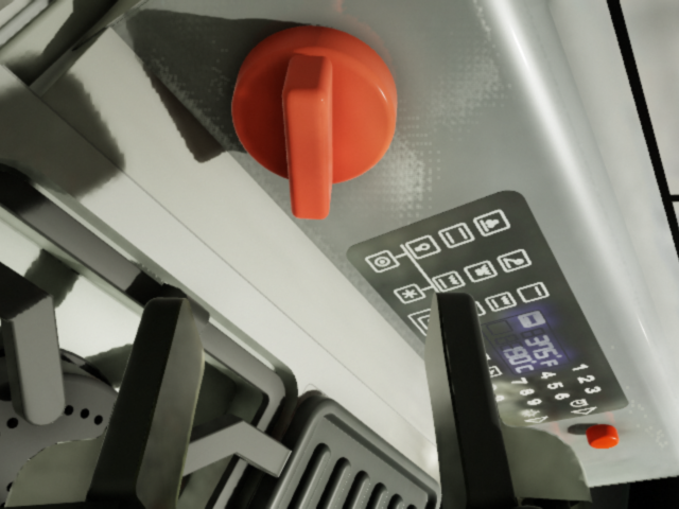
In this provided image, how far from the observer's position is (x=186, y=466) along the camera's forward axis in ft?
0.510

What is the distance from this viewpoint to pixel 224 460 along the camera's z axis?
0.653ft

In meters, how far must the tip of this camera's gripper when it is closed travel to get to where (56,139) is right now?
0.075

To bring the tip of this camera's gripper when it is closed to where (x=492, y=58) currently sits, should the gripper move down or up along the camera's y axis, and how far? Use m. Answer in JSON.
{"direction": "up", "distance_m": 0.060}

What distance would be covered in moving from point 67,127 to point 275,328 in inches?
3.42

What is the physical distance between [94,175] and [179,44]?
39mm

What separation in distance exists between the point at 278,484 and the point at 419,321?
0.081 m

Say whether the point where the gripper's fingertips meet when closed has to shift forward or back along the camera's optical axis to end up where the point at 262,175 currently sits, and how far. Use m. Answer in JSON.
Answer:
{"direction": "forward", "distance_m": 0.060}

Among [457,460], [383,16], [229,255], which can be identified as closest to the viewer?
[457,460]

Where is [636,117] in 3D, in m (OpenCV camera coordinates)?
(0.083, -0.038, 0.159)

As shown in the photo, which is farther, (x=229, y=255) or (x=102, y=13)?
(x=229, y=255)

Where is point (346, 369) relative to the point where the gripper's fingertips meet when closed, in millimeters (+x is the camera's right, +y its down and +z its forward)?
(9, 32, 103)

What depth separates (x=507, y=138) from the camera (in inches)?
6.18

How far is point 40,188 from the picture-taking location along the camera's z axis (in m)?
0.142

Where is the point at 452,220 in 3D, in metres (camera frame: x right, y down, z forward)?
(0.036, -0.011, 0.182)

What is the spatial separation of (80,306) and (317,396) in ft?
0.275

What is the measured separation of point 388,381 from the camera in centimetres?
23.4

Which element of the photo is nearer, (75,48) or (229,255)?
(75,48)

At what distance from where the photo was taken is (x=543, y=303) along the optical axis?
8.33 inches

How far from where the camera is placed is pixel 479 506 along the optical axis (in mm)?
79

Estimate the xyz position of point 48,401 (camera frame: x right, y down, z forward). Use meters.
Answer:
(-0.065, 0.033, 0.128)

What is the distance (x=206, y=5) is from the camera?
13.4 cm

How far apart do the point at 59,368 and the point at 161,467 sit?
2.13 inches

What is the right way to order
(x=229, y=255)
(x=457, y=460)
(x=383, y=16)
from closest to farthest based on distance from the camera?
(x=457, y=460) < (x=383, y=16) < (x=229, y=255)

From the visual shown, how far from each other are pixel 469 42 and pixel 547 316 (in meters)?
0.120

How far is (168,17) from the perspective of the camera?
137 mm
